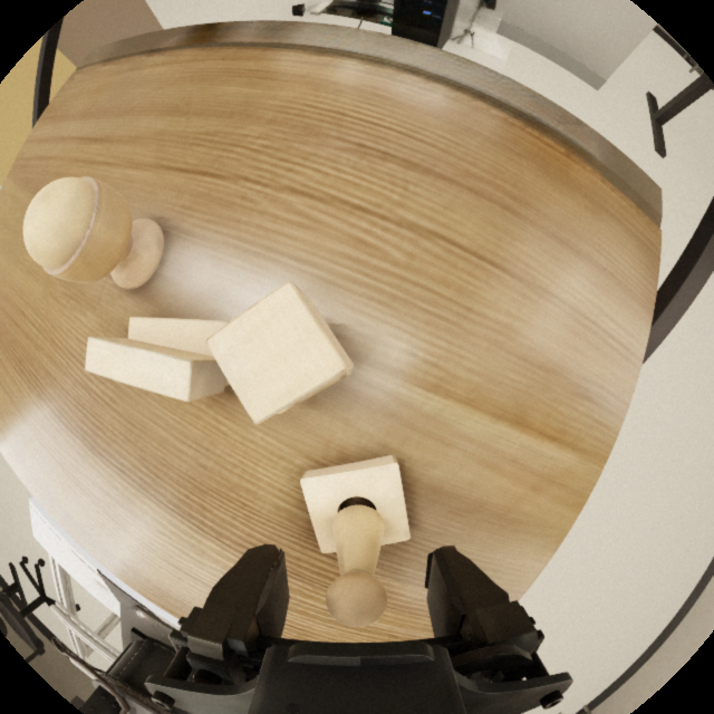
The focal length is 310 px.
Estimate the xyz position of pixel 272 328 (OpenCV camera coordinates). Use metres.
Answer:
(-0.023, -0.008, 0.081)

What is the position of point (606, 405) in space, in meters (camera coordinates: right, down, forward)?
(0.145, 0.028, 0.138)

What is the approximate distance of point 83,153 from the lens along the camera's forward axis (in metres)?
0.141

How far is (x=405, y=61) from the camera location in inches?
5.33

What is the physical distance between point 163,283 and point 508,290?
0.179 metres

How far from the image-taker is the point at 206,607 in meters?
0.056

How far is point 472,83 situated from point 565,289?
0.146 metres

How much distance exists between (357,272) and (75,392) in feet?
0.644

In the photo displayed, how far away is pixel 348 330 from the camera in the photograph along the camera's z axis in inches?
5.51

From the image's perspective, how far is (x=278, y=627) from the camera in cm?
6.8

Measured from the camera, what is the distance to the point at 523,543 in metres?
0.140

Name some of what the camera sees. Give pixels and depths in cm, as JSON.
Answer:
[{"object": "wooden egg cup", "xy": [138, 251], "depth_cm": 12.9}, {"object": "square block", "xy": [344, 480], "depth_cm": 13.1}, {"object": "wooden cube", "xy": [292, 350], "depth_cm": 8.1}, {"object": "wooden block", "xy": [155, 375], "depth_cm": 9.8}]

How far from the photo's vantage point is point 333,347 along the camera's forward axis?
8.1 centimetres

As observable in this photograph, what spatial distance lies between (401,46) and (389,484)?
27.2 centimetres

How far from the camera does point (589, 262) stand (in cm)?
13.7
